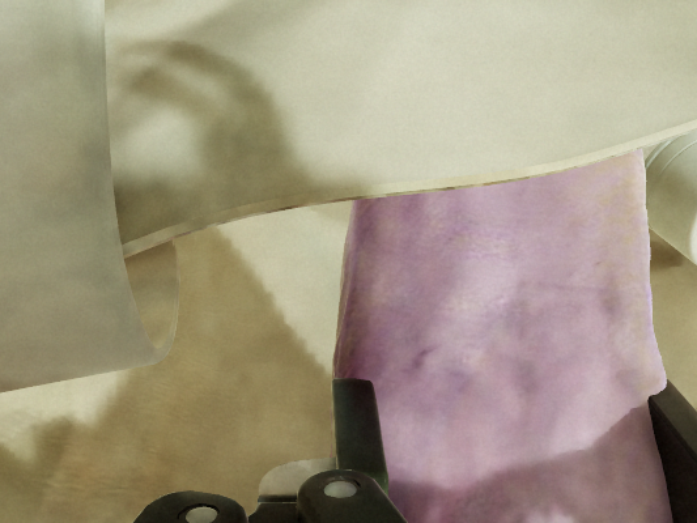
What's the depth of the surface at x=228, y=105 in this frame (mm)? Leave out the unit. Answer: 105
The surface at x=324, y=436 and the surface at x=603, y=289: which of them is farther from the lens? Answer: surface at x=324, y=436
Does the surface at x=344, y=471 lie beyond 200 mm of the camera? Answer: no
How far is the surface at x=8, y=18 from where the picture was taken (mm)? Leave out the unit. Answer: 52
